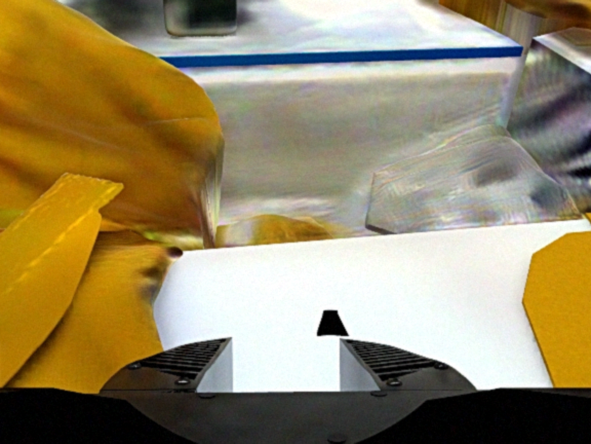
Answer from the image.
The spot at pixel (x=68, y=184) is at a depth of 347mm.
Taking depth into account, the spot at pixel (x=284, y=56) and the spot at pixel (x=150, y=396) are 670mm apart.
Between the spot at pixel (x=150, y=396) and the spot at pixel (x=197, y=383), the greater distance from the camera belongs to the spot at pixel (x=197, y=383).
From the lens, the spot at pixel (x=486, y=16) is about 827mm away.
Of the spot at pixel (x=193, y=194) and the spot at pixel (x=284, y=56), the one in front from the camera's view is the spot at pixel (x=193, y=194).
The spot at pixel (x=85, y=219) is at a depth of 318mm.
